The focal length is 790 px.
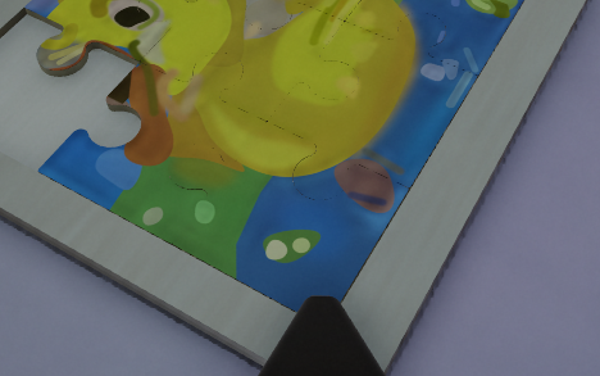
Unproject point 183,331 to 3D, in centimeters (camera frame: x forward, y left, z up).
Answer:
(12.9, 1.8, -2.3)

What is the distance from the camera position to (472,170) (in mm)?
138

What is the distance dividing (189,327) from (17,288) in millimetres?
30

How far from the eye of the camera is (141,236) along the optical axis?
0.13 metres

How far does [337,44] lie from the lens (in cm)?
15.5

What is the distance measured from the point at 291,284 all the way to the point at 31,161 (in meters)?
0.05

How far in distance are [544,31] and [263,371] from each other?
10.1 cm

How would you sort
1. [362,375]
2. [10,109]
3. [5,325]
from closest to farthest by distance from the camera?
1. [362,375]
2. [5,325]
3. [10,109]

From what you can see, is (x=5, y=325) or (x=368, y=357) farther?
(x=5, y=325)

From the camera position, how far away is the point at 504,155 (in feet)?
0.48

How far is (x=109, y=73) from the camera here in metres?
0.15

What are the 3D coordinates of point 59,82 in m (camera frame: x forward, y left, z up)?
(0.154, 0.046, 0.020)

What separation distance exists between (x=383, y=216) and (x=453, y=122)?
0.079 feet

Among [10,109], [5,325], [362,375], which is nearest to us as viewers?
[362,375]

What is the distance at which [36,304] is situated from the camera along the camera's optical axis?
0.13m

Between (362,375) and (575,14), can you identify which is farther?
(575,14)

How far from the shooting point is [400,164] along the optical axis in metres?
0.14

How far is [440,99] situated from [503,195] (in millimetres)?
21

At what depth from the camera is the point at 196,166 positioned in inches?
5.51

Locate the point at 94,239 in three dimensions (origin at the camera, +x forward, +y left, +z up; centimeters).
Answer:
(13.3, 3.4, -0.8)

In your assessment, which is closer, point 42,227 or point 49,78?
point 42,227

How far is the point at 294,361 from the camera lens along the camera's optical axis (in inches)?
3.46
